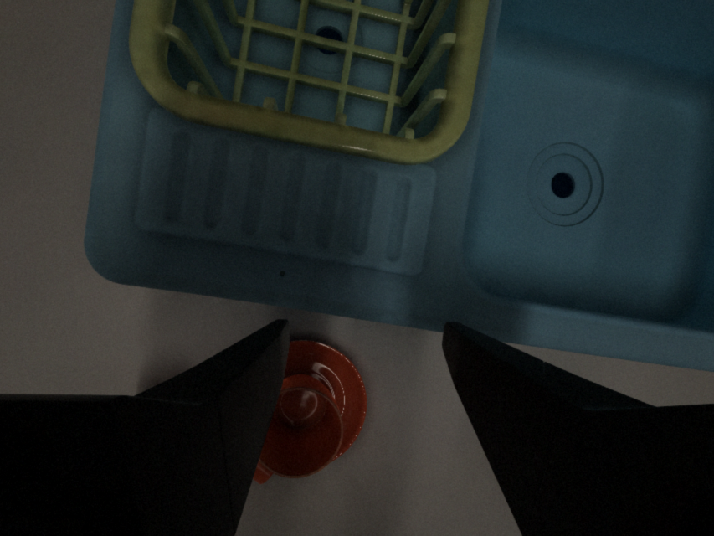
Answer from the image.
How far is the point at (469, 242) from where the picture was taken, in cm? 20.9 centimetres
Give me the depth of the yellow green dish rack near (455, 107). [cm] 13.5 centimetres
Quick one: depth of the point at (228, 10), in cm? 16.7 centimetres
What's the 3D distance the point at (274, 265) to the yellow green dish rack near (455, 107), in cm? 10.4 centimetres
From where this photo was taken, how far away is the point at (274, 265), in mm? 131 millimetres
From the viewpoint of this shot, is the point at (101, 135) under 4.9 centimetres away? No
